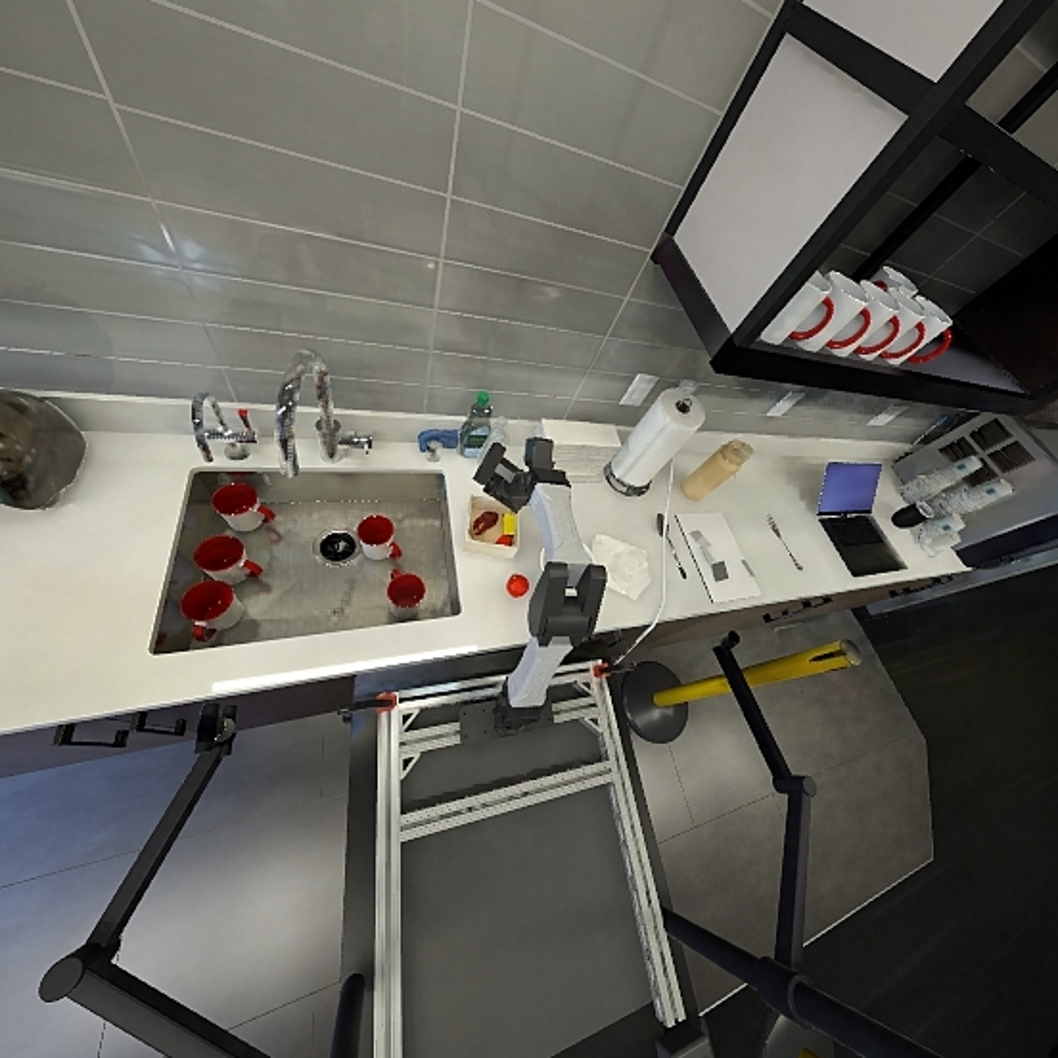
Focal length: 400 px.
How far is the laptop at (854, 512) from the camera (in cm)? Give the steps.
Physical span ~ 43.3 cm
Edge pixels: (841, 462), (870, 574)
Span in pixels = sqrt((870 - 841)**2 + (574 - 462)**2) = 116 px
Depth = focal length * physical span / span in pixels = 400 * 43.3 / 116 = 149.3 cm
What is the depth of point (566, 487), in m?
0.713
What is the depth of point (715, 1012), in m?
1.377
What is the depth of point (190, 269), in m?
0.658
